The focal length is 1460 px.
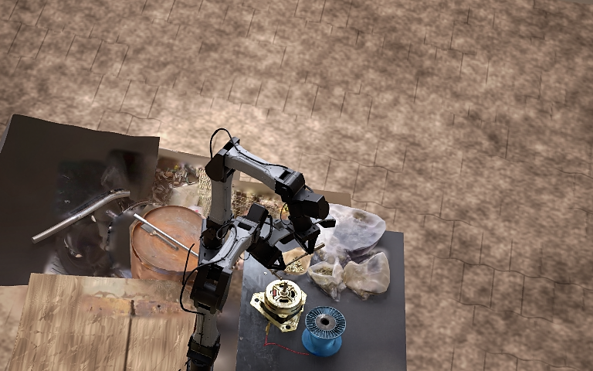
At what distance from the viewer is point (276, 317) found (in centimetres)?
450.2

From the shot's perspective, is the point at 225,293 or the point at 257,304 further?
the point at 257,304

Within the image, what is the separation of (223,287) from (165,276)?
3.434 feet

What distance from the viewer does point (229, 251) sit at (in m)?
4.108

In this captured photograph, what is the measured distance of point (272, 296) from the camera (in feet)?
14.734

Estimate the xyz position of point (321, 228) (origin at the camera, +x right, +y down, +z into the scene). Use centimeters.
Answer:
(8.1, 13.9, 473.8)

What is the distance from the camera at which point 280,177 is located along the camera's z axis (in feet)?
14.133

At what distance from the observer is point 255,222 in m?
4.285

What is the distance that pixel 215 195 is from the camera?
14.797 feet

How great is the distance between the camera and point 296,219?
4.356m

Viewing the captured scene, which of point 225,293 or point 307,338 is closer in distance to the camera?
point 225,293

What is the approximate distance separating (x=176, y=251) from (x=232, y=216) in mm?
577

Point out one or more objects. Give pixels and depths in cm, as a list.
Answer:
- blue spool [323, 337]: 441.6 cm
- beige bag [377, 266]: 468.4 cm

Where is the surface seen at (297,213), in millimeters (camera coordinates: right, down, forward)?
(3, 84, 4341)

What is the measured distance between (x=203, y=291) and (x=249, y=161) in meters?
0.467

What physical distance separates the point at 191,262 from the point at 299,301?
2.343 feet

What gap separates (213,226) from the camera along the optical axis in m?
4.591

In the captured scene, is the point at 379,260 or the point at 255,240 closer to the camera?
the point at 255,240
